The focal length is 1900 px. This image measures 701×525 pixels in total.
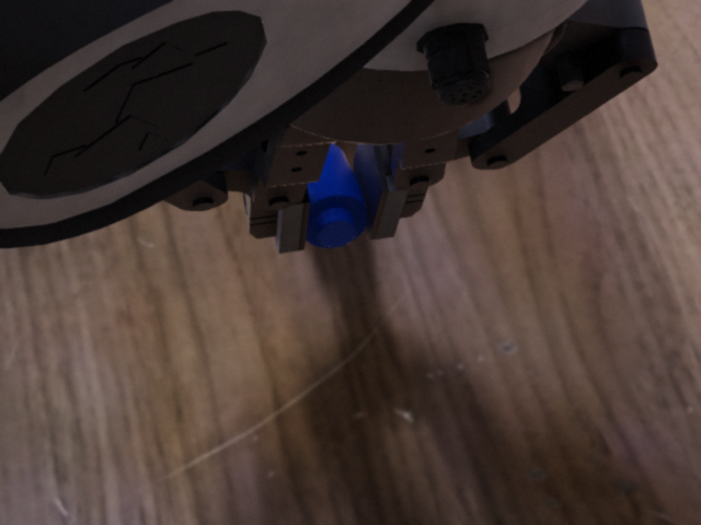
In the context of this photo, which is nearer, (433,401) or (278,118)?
(278,118)

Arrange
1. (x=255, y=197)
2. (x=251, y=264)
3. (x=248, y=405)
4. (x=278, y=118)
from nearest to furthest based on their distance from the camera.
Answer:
(x=278, y=118) → (x=255, y=197) → (x=248, y=405) → (x=251, y=264)

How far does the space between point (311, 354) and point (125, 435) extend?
5.8 centimetres

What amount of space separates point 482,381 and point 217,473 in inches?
3.09

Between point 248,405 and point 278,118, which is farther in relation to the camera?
point 248,405

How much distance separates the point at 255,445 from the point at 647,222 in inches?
5.59

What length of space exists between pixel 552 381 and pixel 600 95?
12.6 cm

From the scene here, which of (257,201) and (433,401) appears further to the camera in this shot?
(433,401)

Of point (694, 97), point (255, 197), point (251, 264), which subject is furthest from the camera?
point (694, 97)

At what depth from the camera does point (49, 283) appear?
553 millimetres

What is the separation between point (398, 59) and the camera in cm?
30.8

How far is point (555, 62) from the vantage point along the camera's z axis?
1.361 feet

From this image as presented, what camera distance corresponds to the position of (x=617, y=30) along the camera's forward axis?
40.7cm

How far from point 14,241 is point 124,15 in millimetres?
45

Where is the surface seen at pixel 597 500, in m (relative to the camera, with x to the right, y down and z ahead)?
(0.065, 0.062, 0.496)

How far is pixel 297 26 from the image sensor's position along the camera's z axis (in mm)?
208

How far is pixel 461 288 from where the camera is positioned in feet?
1.805

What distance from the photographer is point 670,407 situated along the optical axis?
20.40 inches

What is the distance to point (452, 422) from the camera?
51.5 cm

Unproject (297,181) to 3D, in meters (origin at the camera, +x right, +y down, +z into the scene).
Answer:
(-0.012, -0.018, 0.422)

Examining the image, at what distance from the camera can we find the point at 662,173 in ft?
1.913

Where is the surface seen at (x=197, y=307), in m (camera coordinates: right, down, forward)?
(-0.044, 0.013, 0.546)

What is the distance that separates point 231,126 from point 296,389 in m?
0.307
